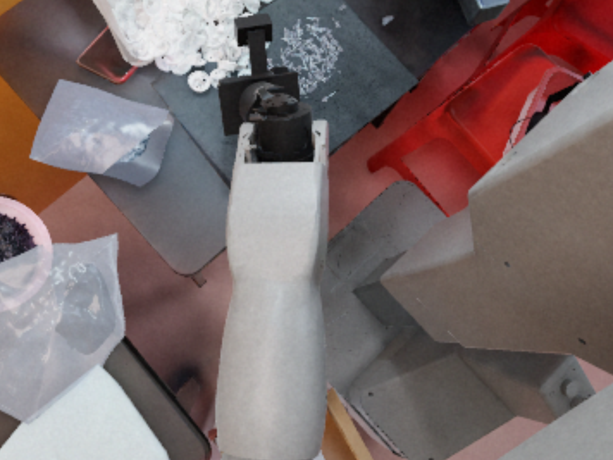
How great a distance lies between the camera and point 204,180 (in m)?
0.781

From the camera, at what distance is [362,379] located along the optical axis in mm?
1185

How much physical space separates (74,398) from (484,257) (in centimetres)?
55.0

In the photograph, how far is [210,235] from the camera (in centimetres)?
76.7

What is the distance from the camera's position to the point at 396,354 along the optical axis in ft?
3.816

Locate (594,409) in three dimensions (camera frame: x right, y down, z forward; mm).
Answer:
(137, 86, 263)

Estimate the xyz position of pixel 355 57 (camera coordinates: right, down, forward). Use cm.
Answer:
(7.6, -27.3, 84.7)

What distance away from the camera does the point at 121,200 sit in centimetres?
75.6

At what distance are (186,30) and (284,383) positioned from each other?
1.873 ft

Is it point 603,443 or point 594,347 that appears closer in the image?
point 603,443

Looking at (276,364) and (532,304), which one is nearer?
(276,364)

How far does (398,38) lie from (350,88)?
127 mm

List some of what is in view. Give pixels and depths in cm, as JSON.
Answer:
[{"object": "clear plastic bag", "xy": [71, 321], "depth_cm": 67.7}, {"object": "red plastic stool", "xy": [476, 136], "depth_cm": 119.1}, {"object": "grey mat", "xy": [359, 100], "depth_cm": 83.2}]

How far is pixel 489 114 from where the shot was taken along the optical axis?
120.5cm

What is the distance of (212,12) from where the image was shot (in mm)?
800

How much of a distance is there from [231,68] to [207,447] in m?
0.553

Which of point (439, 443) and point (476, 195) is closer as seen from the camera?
point (476, 195)

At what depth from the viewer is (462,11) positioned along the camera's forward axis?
0.903 metres
